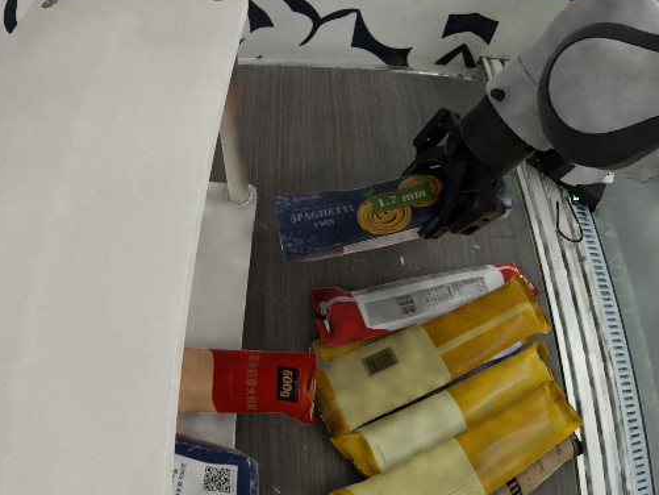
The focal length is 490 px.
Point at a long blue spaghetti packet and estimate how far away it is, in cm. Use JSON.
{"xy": [325, 221], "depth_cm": 52.1}
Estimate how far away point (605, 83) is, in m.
0.254
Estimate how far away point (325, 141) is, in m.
0.727
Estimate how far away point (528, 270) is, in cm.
67.5
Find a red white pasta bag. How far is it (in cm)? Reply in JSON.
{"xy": [349, 320], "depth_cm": 56.3}
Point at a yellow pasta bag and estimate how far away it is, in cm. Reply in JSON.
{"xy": [390, 448], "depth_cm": 50.4}
